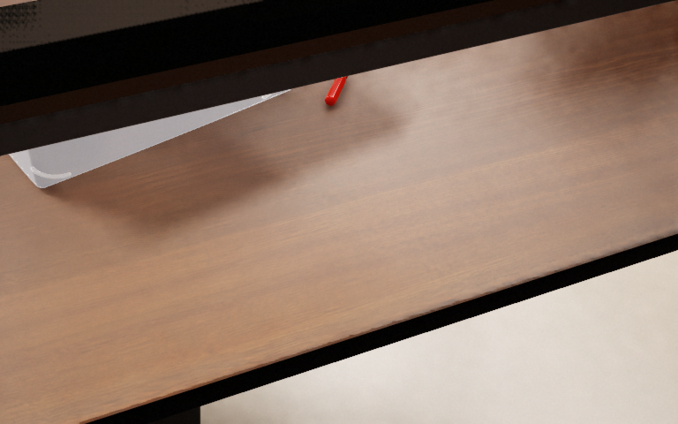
the red handle @ <335, 86> camera depth (centimeters): 118.5
the point at <157, 217> camera distance (centimeters): 104.2
nearest to cam (the point at <661, 18>|the point at <61, 20>): point at <61, 20>
range to the point at <598, 29> (centimeters): 131.1
the point at <600, 203> camera distance (centimeters): 110.1
the point at <48, 293> distance from viewpoint (centimeters): 96.8
